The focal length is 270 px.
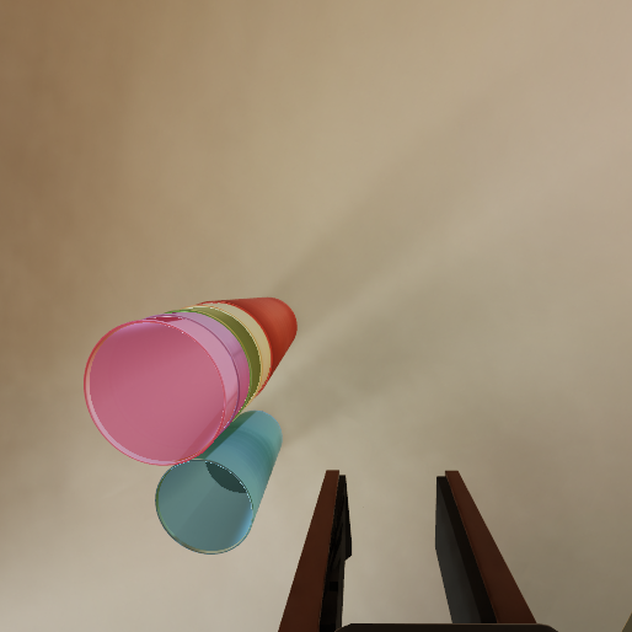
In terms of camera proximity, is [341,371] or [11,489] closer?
[341,371]

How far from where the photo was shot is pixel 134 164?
0.290 m

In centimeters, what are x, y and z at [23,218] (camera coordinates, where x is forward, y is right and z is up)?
(34.1, -28.3, 11.1)

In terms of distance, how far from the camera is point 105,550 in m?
0.418

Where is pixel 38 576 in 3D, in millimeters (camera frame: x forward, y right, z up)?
(455, -302, -290)

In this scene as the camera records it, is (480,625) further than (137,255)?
No

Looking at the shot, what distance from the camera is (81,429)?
1.264 ft

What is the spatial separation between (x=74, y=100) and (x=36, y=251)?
15.7 cm

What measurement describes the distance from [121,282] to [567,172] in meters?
0.435

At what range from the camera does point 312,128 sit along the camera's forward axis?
23.0 cm

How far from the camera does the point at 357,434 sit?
0.955ft

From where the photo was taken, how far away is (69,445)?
1.297 feet

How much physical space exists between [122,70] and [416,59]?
0.274m

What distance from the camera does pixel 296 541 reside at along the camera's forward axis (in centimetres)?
34.1

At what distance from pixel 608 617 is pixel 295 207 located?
0.505 m

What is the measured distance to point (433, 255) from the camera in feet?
0.739

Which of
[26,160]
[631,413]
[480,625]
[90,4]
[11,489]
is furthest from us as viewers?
[11,489]
